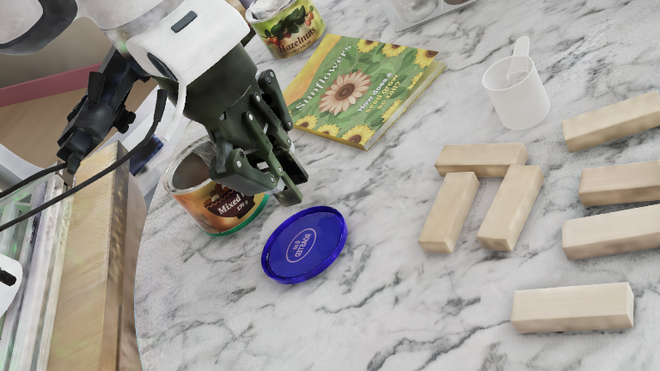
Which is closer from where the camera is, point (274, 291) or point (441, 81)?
point (274, 291)

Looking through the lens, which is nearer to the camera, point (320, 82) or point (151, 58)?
point (151, 58)

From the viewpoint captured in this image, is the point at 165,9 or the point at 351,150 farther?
the point at 351,150

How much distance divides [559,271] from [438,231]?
0.102m

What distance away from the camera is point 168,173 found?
77.6 centimetres

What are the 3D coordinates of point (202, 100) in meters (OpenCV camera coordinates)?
(-0.100, -0.066, 0.599)

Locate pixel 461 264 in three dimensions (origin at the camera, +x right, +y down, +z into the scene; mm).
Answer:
(101, 61, 586)

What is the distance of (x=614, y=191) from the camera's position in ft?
1.786

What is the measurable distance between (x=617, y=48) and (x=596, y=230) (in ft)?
0.736

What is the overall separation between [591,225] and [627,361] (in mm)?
103

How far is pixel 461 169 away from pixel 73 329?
467 mm

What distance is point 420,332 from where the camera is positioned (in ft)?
1.836

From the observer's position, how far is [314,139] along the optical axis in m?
0.815

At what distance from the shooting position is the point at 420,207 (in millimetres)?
656

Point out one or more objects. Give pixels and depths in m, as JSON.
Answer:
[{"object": "blue lid", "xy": [296, 245], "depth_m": 0.695}, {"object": "green magazine", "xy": [369, 88], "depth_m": 0.806}, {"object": "wooden block", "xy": [615, 239], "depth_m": 0.513}]

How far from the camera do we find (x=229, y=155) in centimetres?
61.4

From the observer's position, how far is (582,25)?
724mm

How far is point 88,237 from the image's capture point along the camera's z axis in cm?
96.6
